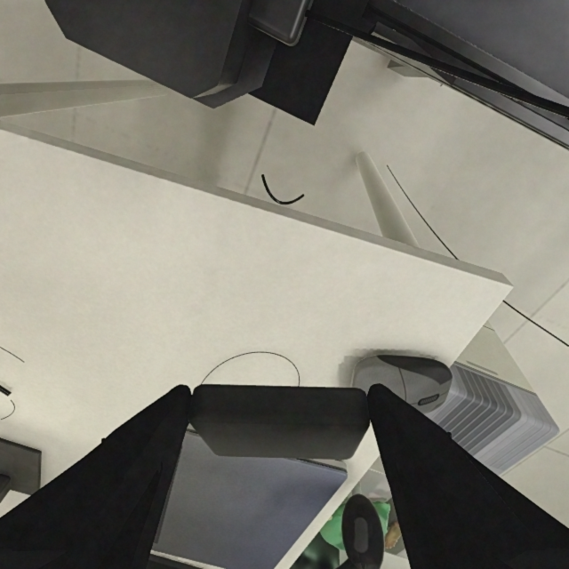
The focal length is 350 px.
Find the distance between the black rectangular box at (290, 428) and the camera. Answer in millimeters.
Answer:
106 millimeters.
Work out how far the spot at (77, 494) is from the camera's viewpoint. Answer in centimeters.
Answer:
7.0 centimeters.
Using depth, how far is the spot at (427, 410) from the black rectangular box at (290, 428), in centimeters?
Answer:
29.6 centimeters.
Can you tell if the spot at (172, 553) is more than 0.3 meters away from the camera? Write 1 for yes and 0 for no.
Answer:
1
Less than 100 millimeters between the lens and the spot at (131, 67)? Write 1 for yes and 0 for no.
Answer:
0
